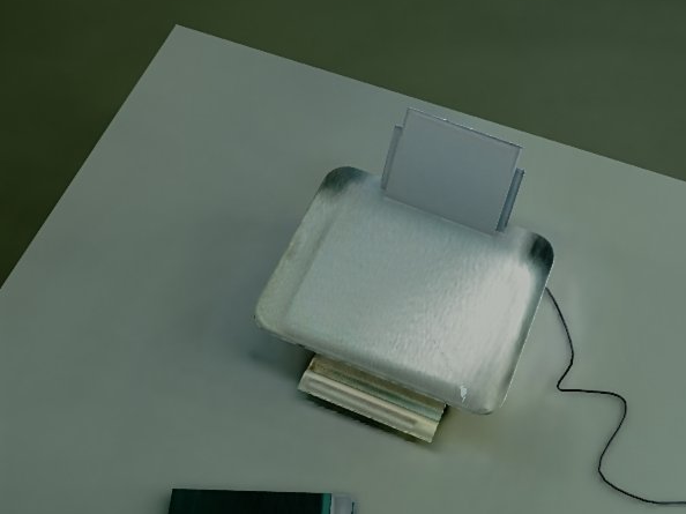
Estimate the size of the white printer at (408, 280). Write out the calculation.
Physical size ≈ 51.5 cm
Endpoints: (356, 412), (469, 128)
Apparent size = √((469 - 356)² + (412 - 128)²) = 306 px
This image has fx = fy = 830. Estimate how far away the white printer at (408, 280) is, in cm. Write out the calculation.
Depth = focal length × physical size / apparent size = 830 × 51.5 / 306 = 139.7 cm
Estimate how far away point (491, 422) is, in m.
1.43
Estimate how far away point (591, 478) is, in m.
1.39
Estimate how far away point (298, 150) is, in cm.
168.0
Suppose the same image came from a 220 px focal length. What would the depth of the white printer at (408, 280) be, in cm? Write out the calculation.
Depth = focal length × physical size / apparent size = 220 × 51.5 / 306 = 37.0 cm
